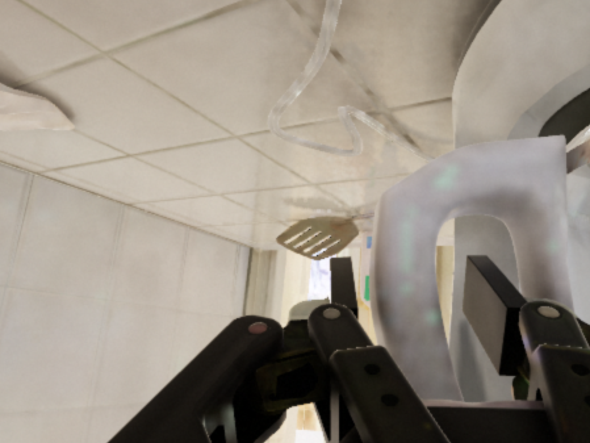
The estimated depth of the slotted turner at (344, 225) from the camera is 54.7 cm.
From the viewpoint of this photo, pixel (281, 16) is 21.3 cm away.
Measured from the camera, pixel (1, 111) is 30.3 cm away.
